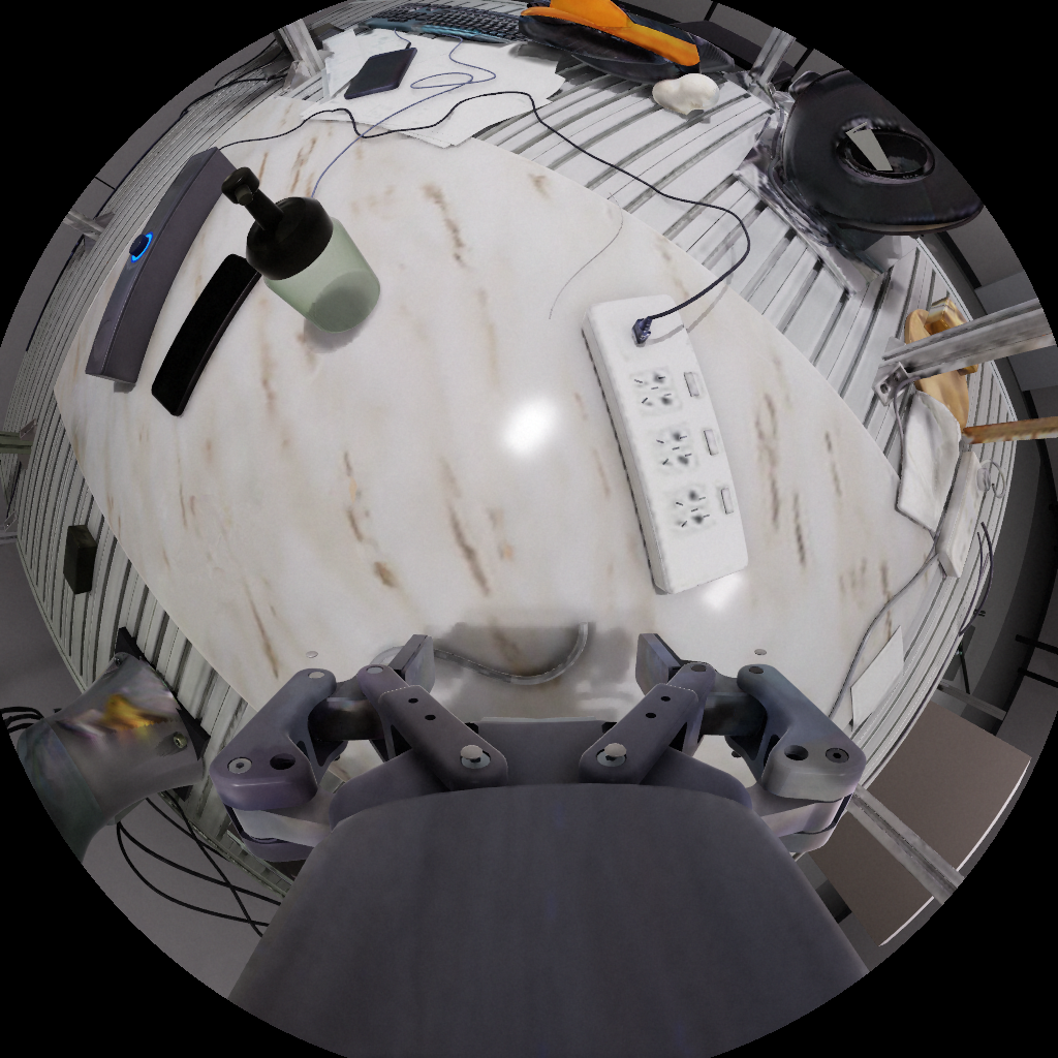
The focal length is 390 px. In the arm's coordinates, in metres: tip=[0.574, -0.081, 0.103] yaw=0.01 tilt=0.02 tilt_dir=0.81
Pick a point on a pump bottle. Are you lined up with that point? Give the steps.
Pump bottle: pixel (318, 253)
Going straight down, the gripper lands at: (530, 589)
Offset right in the image ≈ -0.133 m
Offset up in the image ≈ 0.219 m
Image right, in the arm's axes = (cos(yaw), sin(yaw)) = (cos(0.01), sin(0.01)) = (1.000, 0.010)
Image up, in the arm's axes = (-sin(yaw), cos(yaw)) = (-0.010, 1.000)
Move = offset right * image right + offset up * image up = -0.133 * (1.000, 0.010) + 0.219 * (-0.010, 1.000) = (-0.135, 0.218) m
Goal = tip + move = (0.574, -0.081) + (-0.135, 0.218) = (0.439, 0.137) m
Length of the move = sqrt((-0.135)^2 + 0.218^2) = 0.256 m
Lined up (within 0.02 m)? 0.256 >= 0.02, so no
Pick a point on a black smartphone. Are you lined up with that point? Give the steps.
Black smartphone: pixel (190, 336)
Going straight down, the gripper lands at: (530, 589)
Offset right in the image ≈ -0.346 m
Offset up in the image ≈ 0.239 m
Image right, in the arm's axes = (cos(yaw), sin(yaw)) = (cos(0.01), sin(0.01)) = (1.000, 0.010)
Image up, in the arm's axes = (-sin(yaw), cos(yaw)) = (-0.010, 1.000)
Move = offset right * image right + offset up * image up = -0.346 * (1.000, 0.010) + 0.239 * (-0.010, 1.000) = (-0.348, 0.236) m
Goal = tip + move = (0.574, -0.081) + (-0.348, 0.236) = (0.226, 0.155) m
Length of the move = sqrt((-0.348)^2 + 0.236^2) = 0.420 m
Lined up (within 0.02 m)? 0.420 >= 0.02, so no
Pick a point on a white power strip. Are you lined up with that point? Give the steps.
White power strip: pixel (674, 486)
Going straight down, the gripper lands at: (530, 589)
Offset right in the image ≈ 0.096 m
Offset up in the image ≈ 0.075 m
Image right, in the arm's axes = (cos(yaw), sin(yaw)) = (cos(0.01), sin(0.01)) = (1.000, 0.010)
Image up, in the arm's axes = (-sin(yaw), cos(yaw)) = (-0.010, 1.000)
Move = offset right * image right + offset up * image up = 0.096 * (1.000, 0.010) + 0.075 * (-0.010, 1.000) = (0.095, 0.076) m
Goal = tip + move = (0.574, -0.081) + (0.095, 0.076) = (0.669, -0.005) m
Length of the move = sqrt(0.095^2 + 0.076^2) = 0.122 m
Lined up (within 0.02 m)? 0.122 >= 0.02, so no
